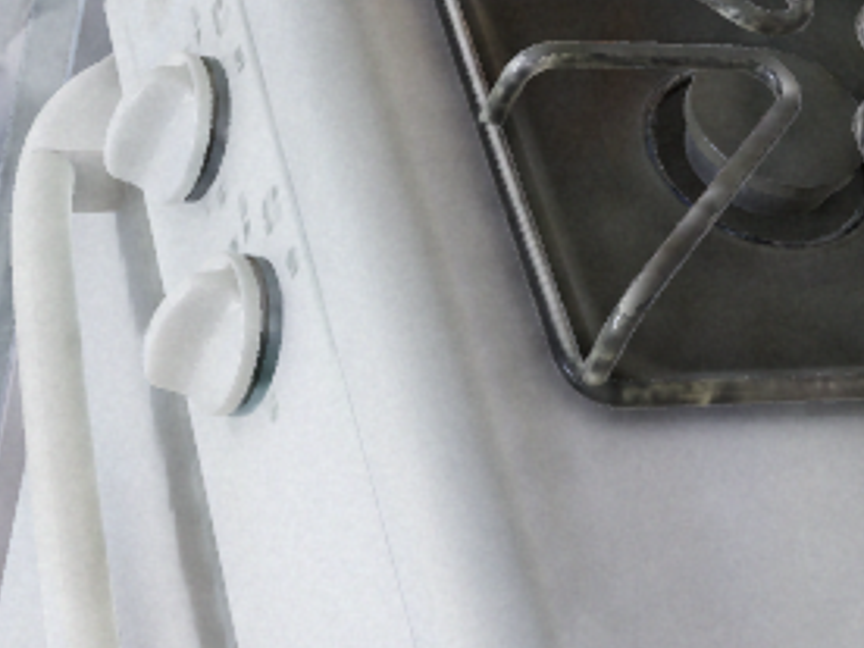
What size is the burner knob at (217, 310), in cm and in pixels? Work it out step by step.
Real size ≈ 5.1 cm
Endpoints: (202, 412), (226, 250)
Size in the image = √((226 - 202)² + (412 - 250)²) = 164 px
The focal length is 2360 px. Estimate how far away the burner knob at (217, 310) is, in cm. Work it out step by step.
Distance from the camera = focal length × real size / size in the image = 2360 × 5.1 / 164 = 73.4 cm
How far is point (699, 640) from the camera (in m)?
0.63
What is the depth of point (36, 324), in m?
0.81
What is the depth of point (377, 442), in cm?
65.8
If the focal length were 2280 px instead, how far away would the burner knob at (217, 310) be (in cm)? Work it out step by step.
Distance from the camera = focal length × real size / size in the image = 2280 × 5.1 / 164 = 70.9 cm
